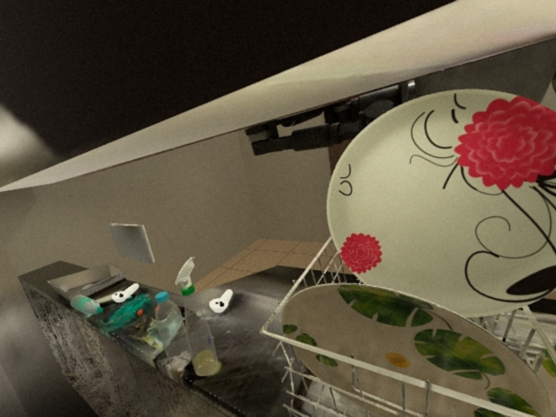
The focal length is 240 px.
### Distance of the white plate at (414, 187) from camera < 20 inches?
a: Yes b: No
a

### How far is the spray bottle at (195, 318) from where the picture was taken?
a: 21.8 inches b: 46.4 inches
a

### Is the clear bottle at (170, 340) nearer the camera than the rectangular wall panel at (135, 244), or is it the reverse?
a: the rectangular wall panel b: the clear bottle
a

